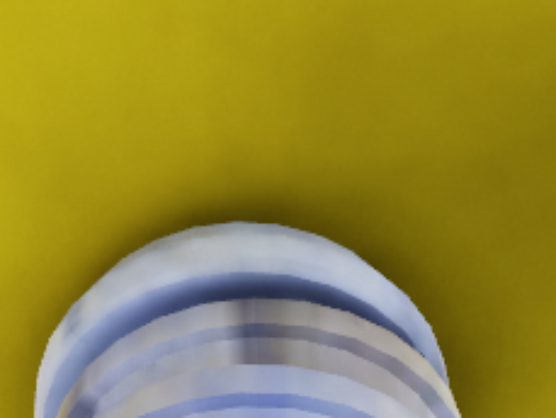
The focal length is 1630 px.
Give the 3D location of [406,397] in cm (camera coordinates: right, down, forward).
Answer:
(0.7, 1.1, 9.5)

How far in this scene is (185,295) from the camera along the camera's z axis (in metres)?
0.10

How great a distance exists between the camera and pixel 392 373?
0.10 meters

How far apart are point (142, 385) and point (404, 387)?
1.5cm

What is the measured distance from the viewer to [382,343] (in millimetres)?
95

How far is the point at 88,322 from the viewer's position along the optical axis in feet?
0.32

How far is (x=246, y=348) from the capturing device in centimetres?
9.2

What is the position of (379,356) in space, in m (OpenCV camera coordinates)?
(0.006, 0.008, 0.094)

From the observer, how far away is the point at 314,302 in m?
0.10

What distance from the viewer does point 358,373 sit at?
3.66 inches

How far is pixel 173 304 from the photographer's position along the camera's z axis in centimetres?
9.5

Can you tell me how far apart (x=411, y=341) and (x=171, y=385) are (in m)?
0.02
